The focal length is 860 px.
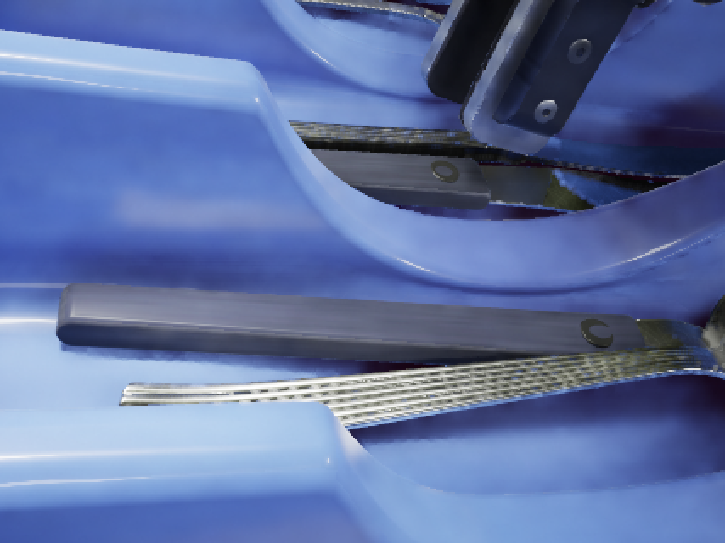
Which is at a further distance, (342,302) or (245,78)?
(342,302)

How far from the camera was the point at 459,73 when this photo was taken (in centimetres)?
20.8

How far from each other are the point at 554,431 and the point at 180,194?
83mm

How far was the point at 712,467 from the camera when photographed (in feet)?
0.549

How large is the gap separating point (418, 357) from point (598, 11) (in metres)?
0.079

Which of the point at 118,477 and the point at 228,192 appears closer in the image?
the point at 118,477

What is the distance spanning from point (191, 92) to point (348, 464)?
0.068 m

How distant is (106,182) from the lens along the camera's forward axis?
0.141m

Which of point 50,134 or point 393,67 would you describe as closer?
point 50,134

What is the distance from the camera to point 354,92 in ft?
0.716

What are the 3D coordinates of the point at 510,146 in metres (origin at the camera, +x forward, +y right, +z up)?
(0.194, 0.034, 0.028)

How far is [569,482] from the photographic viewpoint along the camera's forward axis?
0.156 meters

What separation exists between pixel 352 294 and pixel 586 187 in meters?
0.078

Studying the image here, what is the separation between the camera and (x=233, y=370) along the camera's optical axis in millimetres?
154

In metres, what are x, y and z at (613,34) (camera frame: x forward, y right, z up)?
(0.178, 0.052, 0.049)

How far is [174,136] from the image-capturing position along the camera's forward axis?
138 millimetres

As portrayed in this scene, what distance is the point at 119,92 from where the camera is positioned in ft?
0.431

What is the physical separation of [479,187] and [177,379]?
0.086 m

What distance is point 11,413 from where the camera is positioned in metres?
0.088

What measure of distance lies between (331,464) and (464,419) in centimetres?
7.0

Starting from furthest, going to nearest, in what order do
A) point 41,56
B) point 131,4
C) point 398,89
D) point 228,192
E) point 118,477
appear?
point 398,89 → point 131,4 → point 228,192 → point 41,56 → point 118,477

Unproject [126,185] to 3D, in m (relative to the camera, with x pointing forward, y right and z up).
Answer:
(0.142, -0.039, 0.014)

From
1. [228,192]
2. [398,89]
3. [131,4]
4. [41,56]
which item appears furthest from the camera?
[398,89]
